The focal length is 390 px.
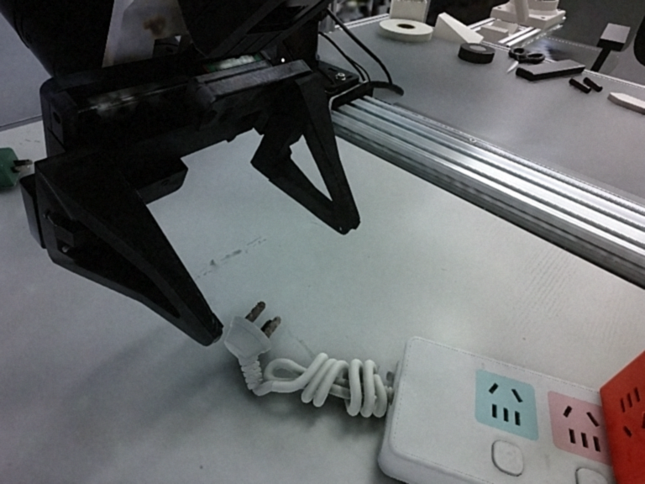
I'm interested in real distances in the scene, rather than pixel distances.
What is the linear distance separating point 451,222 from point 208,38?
1.073ft

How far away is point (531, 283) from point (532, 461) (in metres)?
0.174

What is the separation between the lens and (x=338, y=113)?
0.535 m

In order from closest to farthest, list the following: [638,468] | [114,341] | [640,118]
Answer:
[638,468] → [114,341] → [640,118]

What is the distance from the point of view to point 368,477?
0.221 meters

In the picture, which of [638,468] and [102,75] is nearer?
[102,75]

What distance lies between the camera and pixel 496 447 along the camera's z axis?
206mm

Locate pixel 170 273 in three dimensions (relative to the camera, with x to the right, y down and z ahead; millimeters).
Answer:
(-53, 11, 135)

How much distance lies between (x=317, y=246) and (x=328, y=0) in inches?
9.83

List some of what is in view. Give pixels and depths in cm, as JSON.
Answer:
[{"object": "scissors", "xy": [525, 58], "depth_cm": 74.7}, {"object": "white power strip", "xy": [447, 423], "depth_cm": 21.5}, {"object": "flat elongated block", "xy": [625, 103], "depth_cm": 61.1}, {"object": "black bar", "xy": [574, 68], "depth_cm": 70.5}, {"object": "white block", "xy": [449, 28], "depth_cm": 82.2}]

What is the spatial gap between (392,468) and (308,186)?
6.49 inches

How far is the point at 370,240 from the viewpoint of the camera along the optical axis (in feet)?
1.205

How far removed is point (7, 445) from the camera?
221mm

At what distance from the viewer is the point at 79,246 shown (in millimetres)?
156

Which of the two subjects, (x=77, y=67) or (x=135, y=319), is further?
(x=135, y=319)

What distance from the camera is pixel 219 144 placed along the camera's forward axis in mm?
478

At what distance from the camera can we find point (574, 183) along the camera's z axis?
440mm

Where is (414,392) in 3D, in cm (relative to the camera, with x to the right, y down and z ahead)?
(5.4, 8.8, 22.7)
